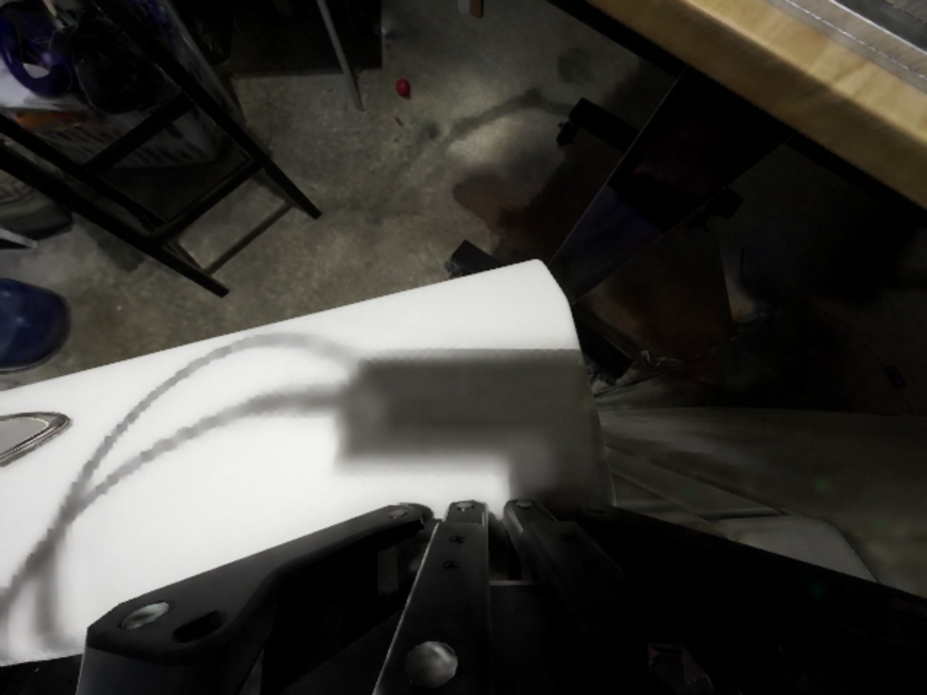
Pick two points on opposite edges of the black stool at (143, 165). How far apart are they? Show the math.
True span ≈ 38.4 cm
Opposite edges: (87, 219), (214, 99)
Span in pixels = √((214 - 87)² + (219 - 99)²) = 175 px
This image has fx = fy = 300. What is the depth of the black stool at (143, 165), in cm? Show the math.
Distance = focal length × true span / span in pixels = 300 × 38.4 / 175 = 65.8 cm
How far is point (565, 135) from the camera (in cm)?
106.2
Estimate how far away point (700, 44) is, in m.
0.217
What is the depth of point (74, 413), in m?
0.133
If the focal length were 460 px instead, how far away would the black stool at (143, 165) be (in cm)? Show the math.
Distance = focal length × true span / span in pixels = 460 × 38.4 / 175 = 100.9 cm
